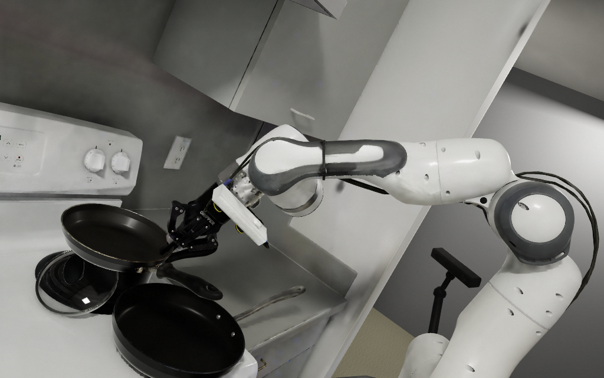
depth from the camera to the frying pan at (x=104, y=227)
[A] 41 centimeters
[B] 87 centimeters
[B]
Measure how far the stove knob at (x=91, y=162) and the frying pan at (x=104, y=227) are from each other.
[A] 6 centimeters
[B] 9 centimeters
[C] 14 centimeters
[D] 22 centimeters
[D]
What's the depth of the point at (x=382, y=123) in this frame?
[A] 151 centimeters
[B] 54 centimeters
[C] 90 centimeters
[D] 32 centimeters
[A]
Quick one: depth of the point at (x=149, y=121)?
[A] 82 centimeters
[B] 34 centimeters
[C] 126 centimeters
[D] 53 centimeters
[C]
